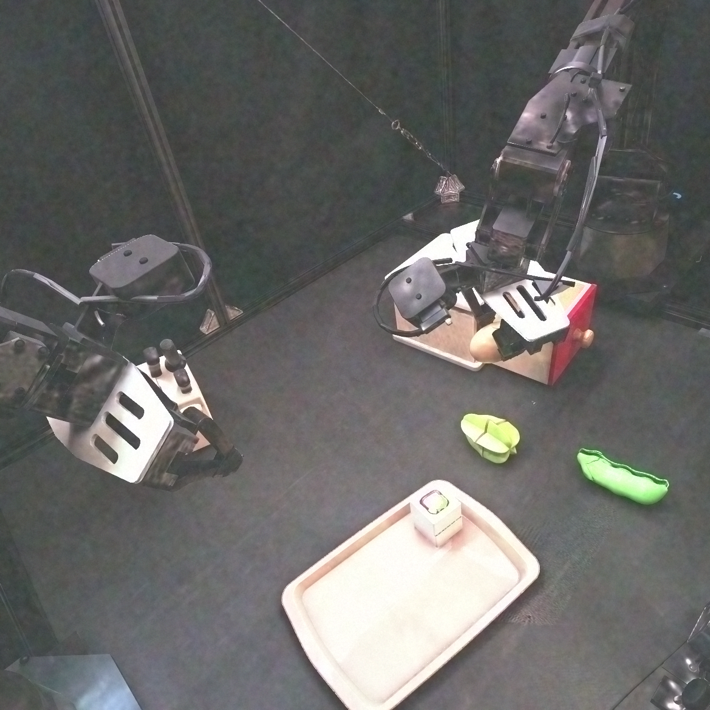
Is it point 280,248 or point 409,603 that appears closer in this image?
point 409,603

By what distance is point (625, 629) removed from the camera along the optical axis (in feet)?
1.579

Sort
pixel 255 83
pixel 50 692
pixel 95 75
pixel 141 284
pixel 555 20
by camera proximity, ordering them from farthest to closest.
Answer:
pixel 555 20, pixel 255 83, pixel 95 75, pixel 50 692, pixel 141 284

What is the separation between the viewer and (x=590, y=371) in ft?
2.403

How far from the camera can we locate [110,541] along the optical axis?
630 mm

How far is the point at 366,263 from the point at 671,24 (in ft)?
1.971

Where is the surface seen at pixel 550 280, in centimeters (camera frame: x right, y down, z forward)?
(15.6, -6.0, 44.2)

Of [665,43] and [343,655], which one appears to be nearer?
[343,655]

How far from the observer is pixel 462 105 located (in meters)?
1.090

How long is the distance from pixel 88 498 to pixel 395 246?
2.243ft

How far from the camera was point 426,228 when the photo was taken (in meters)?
1.072

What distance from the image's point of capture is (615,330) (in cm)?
78.9

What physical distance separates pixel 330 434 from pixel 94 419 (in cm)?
39.4

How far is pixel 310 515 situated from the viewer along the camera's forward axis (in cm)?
61.9

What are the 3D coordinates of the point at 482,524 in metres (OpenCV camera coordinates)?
(0.132, 0.174, 0.571)

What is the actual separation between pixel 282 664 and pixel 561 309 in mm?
404

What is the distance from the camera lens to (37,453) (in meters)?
0.760
